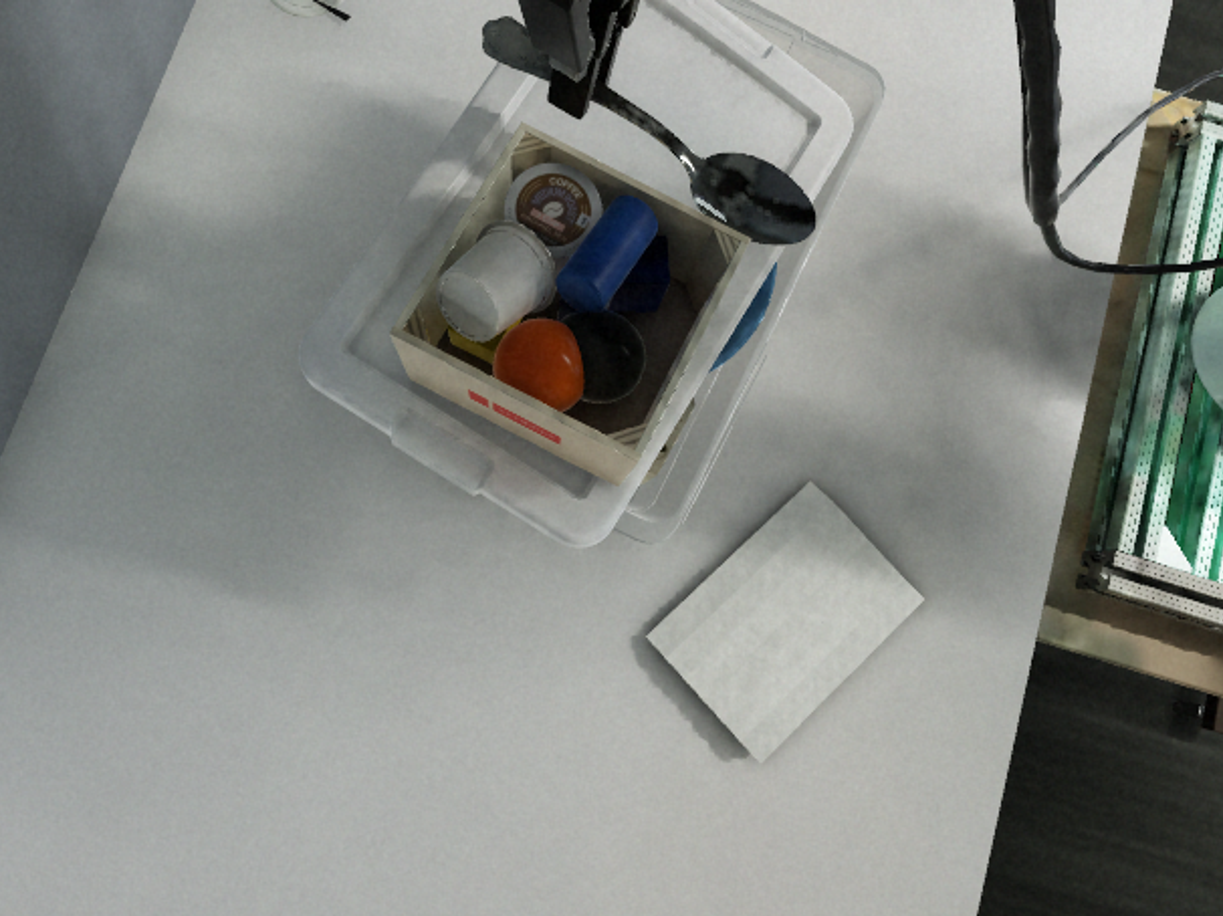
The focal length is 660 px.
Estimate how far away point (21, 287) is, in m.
0.442
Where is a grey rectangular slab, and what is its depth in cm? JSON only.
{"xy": [725, 630], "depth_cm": 46.8}
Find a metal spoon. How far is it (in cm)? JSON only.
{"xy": [725, 190], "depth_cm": 36.3}
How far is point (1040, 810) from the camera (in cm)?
152.8
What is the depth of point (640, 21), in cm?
40.1
